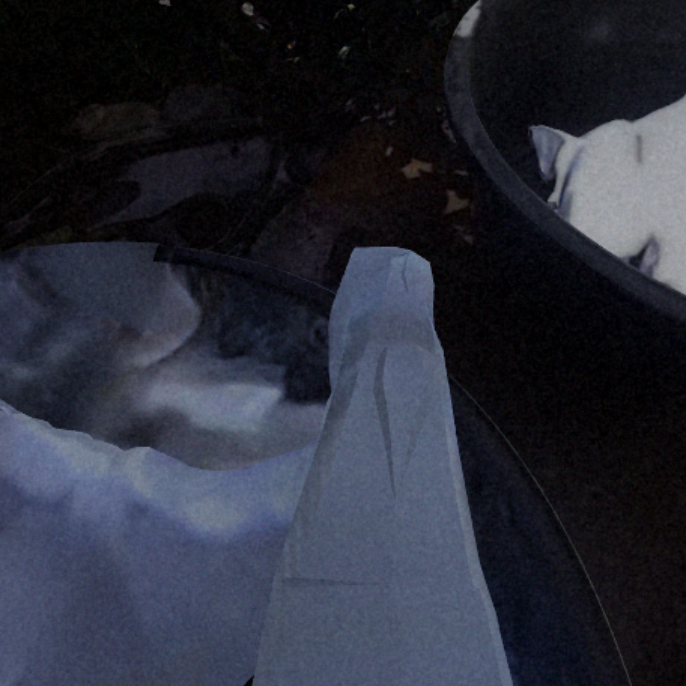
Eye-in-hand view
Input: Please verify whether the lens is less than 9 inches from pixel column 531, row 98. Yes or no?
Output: No.
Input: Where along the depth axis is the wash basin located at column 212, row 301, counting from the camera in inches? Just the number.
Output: 9.7
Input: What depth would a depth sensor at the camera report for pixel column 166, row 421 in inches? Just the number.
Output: 8.2
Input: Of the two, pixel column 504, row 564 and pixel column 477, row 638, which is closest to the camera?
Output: pixel column 477, row 638
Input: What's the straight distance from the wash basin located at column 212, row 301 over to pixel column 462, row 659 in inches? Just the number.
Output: 8.8
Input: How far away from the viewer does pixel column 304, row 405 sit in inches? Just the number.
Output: 8.6
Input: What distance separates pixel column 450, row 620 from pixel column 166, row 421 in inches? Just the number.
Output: 7.1
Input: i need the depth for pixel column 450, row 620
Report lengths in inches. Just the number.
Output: 2.7
